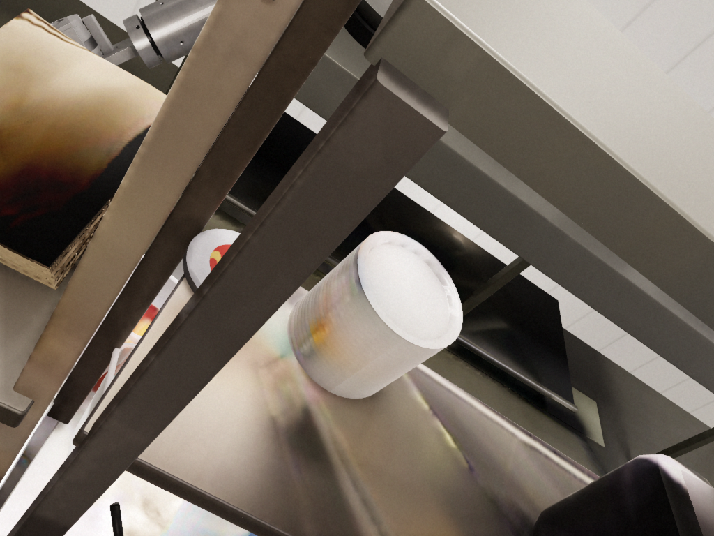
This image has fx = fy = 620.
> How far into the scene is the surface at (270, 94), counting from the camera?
21.7 inches
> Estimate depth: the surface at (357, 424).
25.6 inches
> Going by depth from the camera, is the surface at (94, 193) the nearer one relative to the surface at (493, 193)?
yes
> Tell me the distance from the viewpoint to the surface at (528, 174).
10.9 inches
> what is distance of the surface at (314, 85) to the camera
84.7 inches
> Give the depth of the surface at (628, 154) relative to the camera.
10.8 inches
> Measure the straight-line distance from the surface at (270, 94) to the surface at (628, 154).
14.0 inches
